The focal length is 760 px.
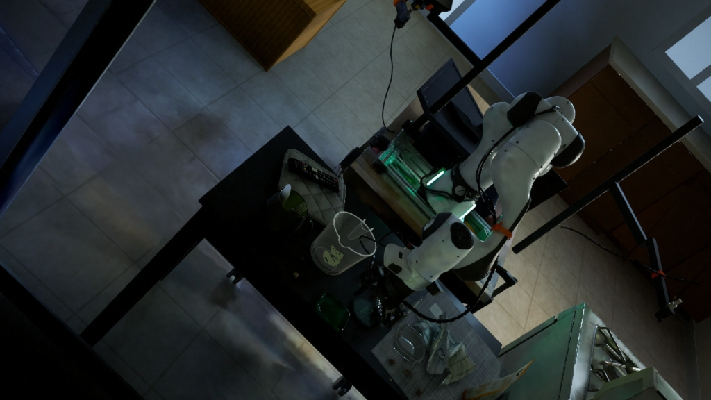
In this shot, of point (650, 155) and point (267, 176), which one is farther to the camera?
point (650, 155)

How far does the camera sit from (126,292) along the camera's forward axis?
2001mm

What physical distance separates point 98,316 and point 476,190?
45.45 inches

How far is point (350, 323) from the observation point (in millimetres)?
1858

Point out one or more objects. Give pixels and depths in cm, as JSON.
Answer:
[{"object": "green lid", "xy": [357, 305], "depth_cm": 190.7}, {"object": "small clear plastic container", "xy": [410, 349], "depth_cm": 194.9}, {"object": "black remote control", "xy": [315, 174], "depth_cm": 206.4}, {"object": "checked towel", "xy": [443, 359], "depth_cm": 191.3}]

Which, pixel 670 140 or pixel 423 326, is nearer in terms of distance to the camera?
pixel 423 326

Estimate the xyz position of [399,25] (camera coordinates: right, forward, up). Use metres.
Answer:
(0.122, 2.105, 0.482)

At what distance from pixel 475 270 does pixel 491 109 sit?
65.1 cm

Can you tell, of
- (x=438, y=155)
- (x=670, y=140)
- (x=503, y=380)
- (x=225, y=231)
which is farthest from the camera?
(x=438, y=155)

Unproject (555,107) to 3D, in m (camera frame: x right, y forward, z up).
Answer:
(0.498, 1.905, 0.231)

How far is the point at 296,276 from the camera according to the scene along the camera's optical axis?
5.952 ft

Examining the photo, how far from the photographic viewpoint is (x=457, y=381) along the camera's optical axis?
6.582ft

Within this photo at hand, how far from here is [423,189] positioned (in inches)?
95.11

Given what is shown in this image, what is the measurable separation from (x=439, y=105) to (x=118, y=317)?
47.66 inches

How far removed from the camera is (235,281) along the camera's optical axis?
270.5cm

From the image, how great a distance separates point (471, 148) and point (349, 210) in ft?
2.141

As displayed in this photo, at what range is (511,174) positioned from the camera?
1.795 m

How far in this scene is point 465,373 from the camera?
200.7 cm
